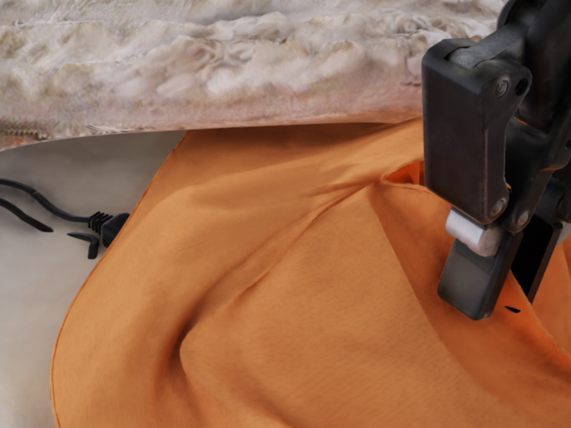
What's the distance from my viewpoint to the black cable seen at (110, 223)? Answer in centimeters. 61 cm from the camera.
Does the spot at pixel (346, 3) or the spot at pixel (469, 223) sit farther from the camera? My answer is the spot at pixel (346, 3).
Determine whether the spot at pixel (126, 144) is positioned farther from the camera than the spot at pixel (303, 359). yes
